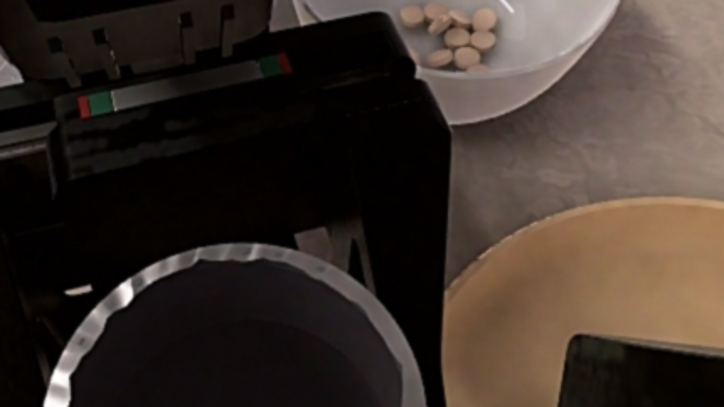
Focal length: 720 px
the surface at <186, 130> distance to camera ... 12.7 cm
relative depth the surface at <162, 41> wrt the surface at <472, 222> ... -19.0 cm
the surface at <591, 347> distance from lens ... 6.9 cm
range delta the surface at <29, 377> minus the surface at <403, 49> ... -3.5 cm
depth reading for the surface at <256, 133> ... 12.7 cm
